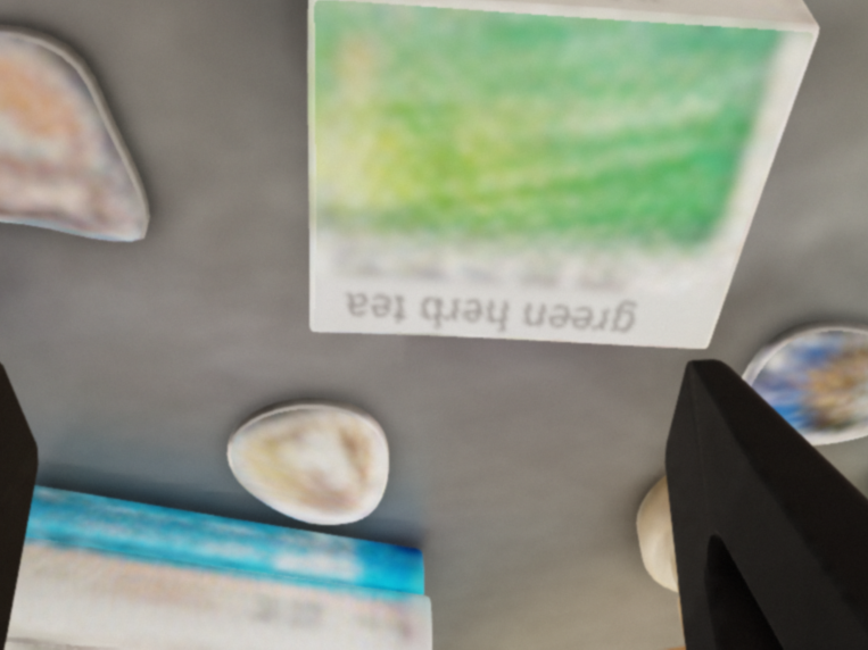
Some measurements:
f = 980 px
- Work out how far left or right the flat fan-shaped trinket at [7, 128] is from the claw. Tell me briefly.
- Around 10.1 cm to the left.
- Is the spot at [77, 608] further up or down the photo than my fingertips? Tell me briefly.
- The spot at [77, 608] is further down in the photo.
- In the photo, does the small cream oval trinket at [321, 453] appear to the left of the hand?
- yes
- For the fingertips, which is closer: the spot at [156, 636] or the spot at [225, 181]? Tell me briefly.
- The nearer one: the spot at [225, 181].
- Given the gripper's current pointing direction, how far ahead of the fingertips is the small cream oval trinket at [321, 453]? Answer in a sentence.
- It's 15.3 cm.
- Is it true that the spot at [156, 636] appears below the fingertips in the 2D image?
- Yes.
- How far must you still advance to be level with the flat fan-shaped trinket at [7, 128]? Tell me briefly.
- Roughly 15.5 cm.
